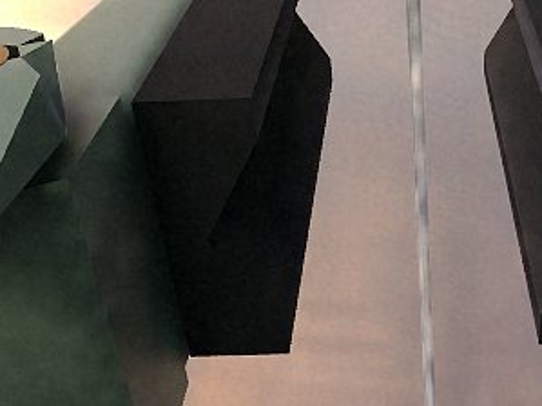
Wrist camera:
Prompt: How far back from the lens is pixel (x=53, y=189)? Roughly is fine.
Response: About 2 in.

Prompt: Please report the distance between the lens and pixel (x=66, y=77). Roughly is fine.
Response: About 2 in.

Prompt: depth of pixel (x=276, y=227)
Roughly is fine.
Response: About 3 in.

